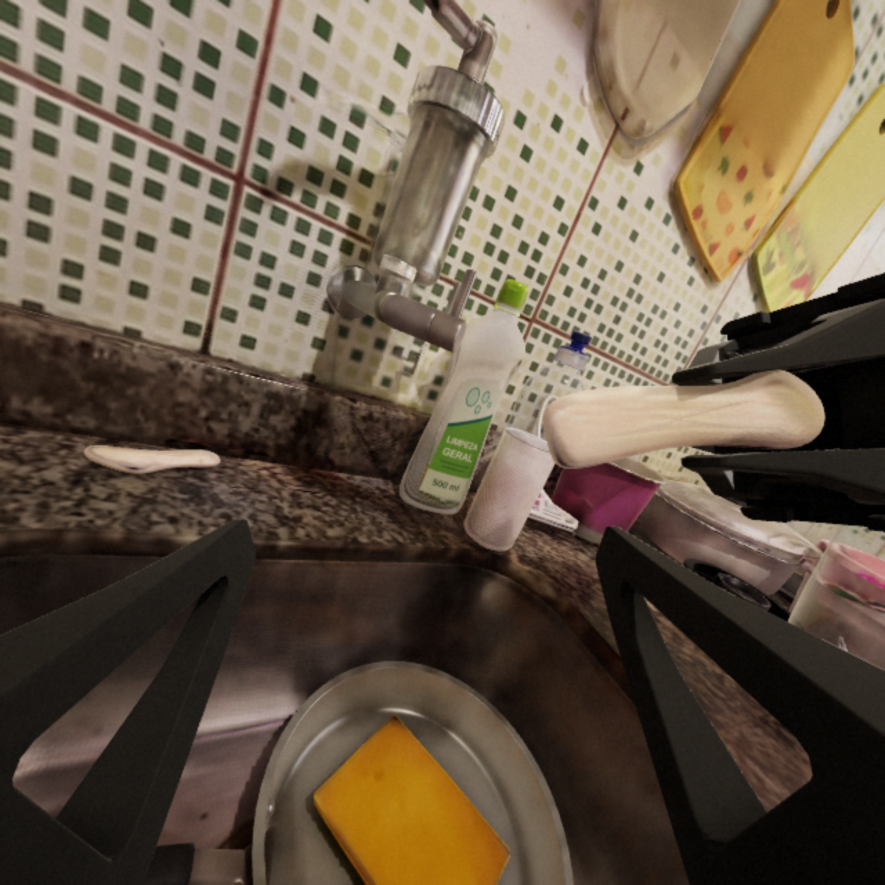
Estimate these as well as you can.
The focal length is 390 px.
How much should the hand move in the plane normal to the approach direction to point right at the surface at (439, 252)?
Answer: right 0.7 cm / up 5.2 cm
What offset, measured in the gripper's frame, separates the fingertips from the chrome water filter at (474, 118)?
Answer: right 3.1 cm / up 13.3 cm / forward 25.4 cm
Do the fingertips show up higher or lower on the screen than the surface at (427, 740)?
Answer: higher
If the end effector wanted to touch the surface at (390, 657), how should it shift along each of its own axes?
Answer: left 4.3 cm / down 28.8 cm / forward 13.2 cm
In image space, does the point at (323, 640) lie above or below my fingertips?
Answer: below
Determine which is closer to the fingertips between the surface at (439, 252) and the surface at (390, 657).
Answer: the surface at (439, 252)
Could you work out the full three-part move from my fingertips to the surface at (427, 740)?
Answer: left 0.7 cm / down 31.5 cm / forward 7.4 cm
